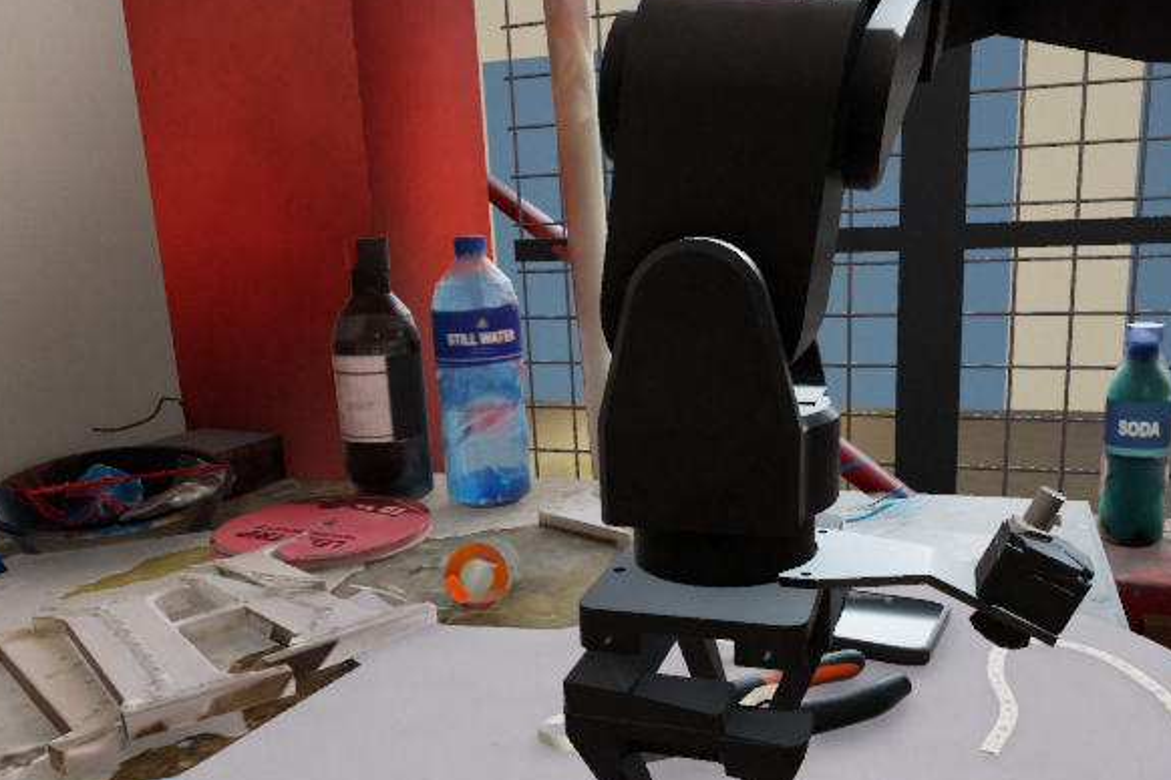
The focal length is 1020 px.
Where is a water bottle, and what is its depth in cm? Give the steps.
Position in the image: (497, 445)
Opposite edges: (471, 255), (488, 508)
Size in the image = sqrt((488 - 471)^2 + (508 - 255)^2) = 254 px
True size: about 22.6 cm
Distance from the camera = focal length * true size / size in the image = 1020 * 22.6 / 254 = 90.8 cm
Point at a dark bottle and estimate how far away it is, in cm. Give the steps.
Position in the image: (385, 435)
Opposite edges: (336, 390), (424, 382)
Size in the image = sqrt((424 - 336)^2 + (390 - 382)^2) = 88 px
True size: about 8.0 cm
Distance from the camera = focal length * true size / size in the image = 1020 * 8.0 / 88 = 92.7 cm
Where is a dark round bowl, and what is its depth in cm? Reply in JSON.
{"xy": [137, 511], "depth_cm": 87.4}
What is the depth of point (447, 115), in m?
1.091
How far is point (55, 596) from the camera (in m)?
0.761
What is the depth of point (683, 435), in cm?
27.8
